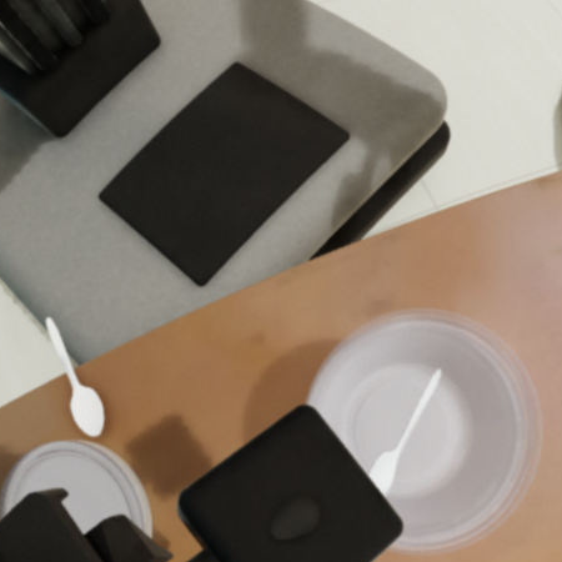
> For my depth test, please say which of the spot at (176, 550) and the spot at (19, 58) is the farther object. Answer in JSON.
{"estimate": "spot at (19, 58)"}
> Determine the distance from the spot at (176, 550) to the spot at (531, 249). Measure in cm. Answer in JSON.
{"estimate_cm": 32.9}
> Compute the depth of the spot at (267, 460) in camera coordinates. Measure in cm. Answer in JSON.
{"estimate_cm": 11.3}
